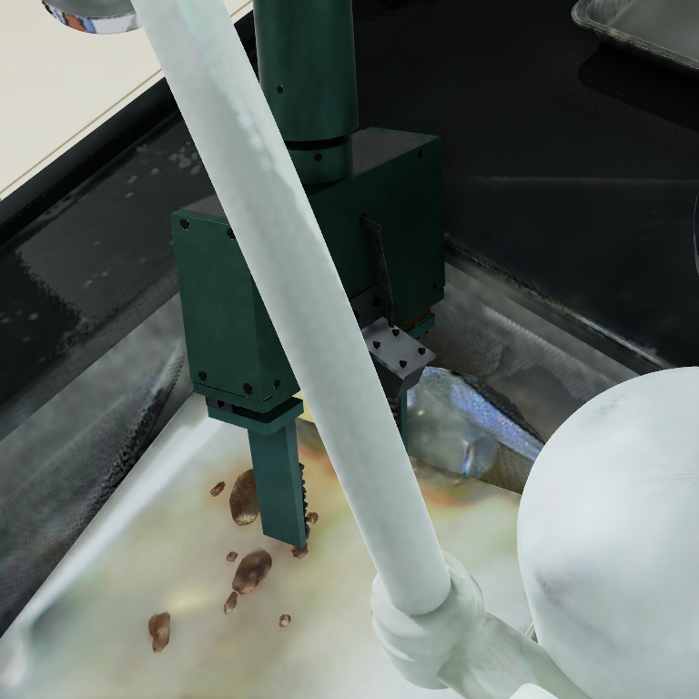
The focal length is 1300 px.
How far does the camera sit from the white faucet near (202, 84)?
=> The picture puts the white faucet near (202, 84) at a depth of 287 mm.
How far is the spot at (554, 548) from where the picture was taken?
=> From the look of it, the spot at (554, 548) is 347 mm from the camera.
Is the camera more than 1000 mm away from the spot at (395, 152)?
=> No
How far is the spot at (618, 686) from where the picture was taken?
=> The depth of the spot at (618, 686) is 338 mm.
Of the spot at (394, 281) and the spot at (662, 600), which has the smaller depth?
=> Between the spot at (394, 281) and the spot at (662, 600), the one closer to the camera is the spot at (662, 600).
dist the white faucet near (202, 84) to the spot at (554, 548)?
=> As the crow flies, the white faucet near (202, 84) to the spot at (554, 548) is 154 mm.
